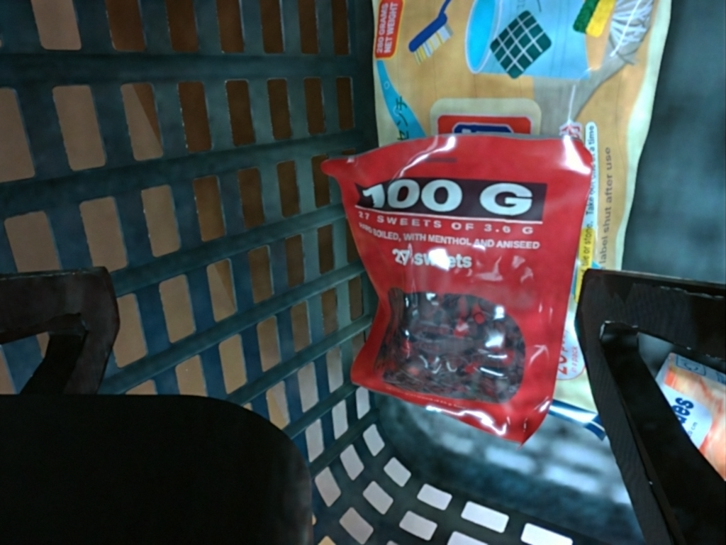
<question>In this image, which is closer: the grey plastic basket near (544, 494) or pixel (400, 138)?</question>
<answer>pixel (400, 138)</answer>
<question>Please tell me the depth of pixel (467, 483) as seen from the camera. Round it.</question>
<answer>33 cm</answer>
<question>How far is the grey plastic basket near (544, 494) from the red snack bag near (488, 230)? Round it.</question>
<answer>18 cm</answer>
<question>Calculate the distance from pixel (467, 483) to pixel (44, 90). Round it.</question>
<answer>30 cm</answer>
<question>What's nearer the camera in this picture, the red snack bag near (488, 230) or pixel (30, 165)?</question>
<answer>the red snack bag near (488, 230)</answer>
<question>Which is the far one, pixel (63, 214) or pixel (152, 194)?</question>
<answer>pixel (152, 194)</answer>
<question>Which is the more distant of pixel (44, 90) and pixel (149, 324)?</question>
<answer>pixel (149, 324)</answer>
